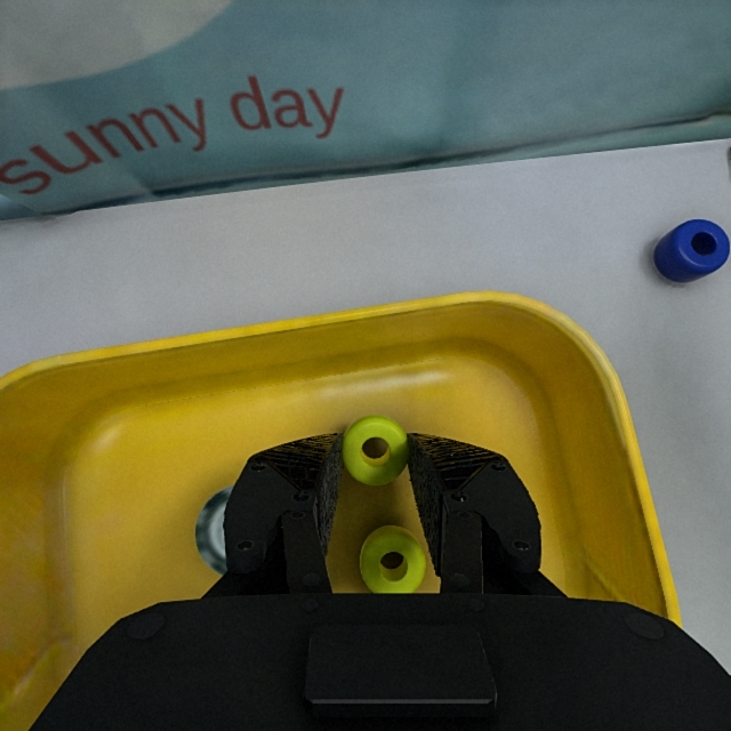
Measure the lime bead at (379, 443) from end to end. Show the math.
Real span ≈ 2.7 cm
Edge pixels: (350, 474), (399, 424)
Apparent span = √((399 − 350)² + (474 − 424)²) = 70 px
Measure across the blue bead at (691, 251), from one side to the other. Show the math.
Real span ≈ 2.8 cm
Edge pixels: (678, 225), (704, 277)
Apparent span = √((704 − 678)² + (277 − 225)²) = 58 px
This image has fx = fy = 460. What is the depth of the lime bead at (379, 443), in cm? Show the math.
Depth = focal length × real span / apparent span = 460 × 2.7 / 70 = 17.7 cm
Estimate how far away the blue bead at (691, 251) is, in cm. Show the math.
Depth = focal length × real span / apparent span = 460 × 2.8 / 58 = 22.2 cm
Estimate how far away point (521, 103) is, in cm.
23.2
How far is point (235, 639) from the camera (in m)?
0.060
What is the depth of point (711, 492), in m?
0.217
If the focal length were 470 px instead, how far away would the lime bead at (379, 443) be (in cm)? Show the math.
Depth = focal length × real span / apparent span = 470 × 2.7 / 70 = 18.1 cm
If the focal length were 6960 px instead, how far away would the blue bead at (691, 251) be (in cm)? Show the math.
Depth = focal length × real span / apparent span = 6960 × 2.8 / 58 = 336.0 cm
